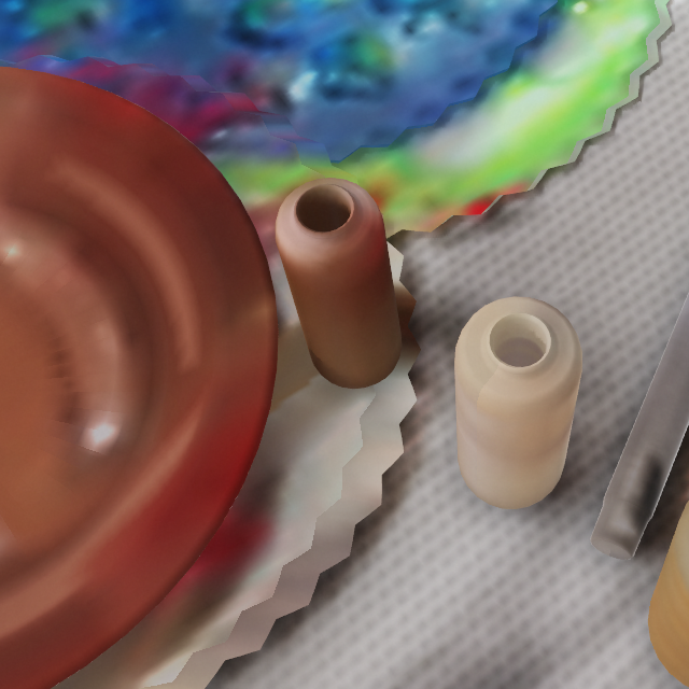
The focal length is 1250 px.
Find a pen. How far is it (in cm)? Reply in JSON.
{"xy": [621, 530], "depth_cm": 23.5}
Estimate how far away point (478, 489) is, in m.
0.237
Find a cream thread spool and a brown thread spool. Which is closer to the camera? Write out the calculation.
Cream thread spool: pixel (525, 382), depth ≈ 19.8 cm
Brown thread spool: pixel (328, 225), depth ≈ 22.4 cm
Depths: 19.8 < 22.4
Closer: cream thread spool
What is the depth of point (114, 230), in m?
0.265
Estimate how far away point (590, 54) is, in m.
0.298
